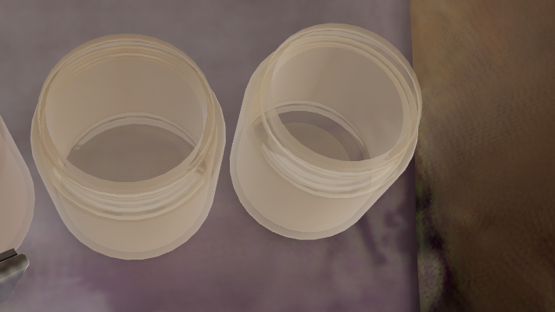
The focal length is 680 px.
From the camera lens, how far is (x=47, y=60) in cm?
27.6

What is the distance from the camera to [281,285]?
0.841 feet

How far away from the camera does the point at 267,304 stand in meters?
0.253

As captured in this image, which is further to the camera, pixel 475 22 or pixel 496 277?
pixel 475 22

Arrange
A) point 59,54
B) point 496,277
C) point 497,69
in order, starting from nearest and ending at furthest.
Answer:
point 496,277 → point 497,69 → point 59,54

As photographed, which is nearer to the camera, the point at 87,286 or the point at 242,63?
the point at 87,286

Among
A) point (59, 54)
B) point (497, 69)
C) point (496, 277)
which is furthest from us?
point (59, 54)

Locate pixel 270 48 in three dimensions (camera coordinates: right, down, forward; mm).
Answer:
(-3, -47, 293)

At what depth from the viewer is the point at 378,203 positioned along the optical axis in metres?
0.274

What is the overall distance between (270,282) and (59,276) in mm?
78

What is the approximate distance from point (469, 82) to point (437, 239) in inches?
2.44

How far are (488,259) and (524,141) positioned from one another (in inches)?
1.71

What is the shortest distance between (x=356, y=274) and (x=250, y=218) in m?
0.047

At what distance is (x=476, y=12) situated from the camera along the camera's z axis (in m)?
0.267

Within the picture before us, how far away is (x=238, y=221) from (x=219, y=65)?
0.226 ft

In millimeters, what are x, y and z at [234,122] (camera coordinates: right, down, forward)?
(-18, -14, 278)

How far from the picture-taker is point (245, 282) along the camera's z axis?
25.5cm

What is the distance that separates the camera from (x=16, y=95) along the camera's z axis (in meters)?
0.269

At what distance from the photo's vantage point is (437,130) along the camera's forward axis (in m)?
0.268

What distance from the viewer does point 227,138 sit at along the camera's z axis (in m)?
0.275

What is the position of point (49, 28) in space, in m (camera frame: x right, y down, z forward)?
(-0.095, -0.053, 0.281)

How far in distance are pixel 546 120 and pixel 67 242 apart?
178 mm

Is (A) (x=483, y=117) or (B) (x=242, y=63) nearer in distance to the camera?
(A) (x=483, y=117)
